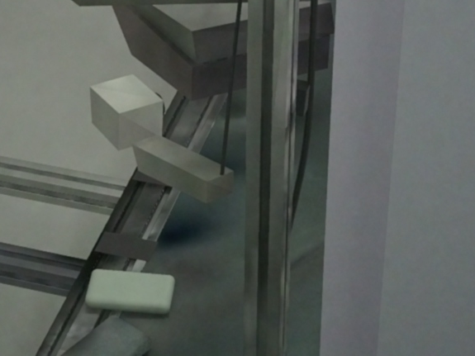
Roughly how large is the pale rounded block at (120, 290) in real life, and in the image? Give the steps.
Actual size ~ 8.3 cm
Endpoints: (88, 288), (172, 295)
Size in pixels = sqrt((172 - 88)**2 + (295 - 288)**2) = 84 px
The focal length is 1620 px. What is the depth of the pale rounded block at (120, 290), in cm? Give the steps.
Distance from the camera = focal length * actual size / size in pixels = 1620 * 8.3 / 84 = 160.1 cm
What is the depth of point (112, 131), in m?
1.297
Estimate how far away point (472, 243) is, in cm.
108.2
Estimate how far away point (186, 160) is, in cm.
125.2
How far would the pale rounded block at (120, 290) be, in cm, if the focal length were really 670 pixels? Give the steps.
Distance from the camera = focal length * actual size / size in pixels = 670 * 8.3 / 84 = 66.2 cm
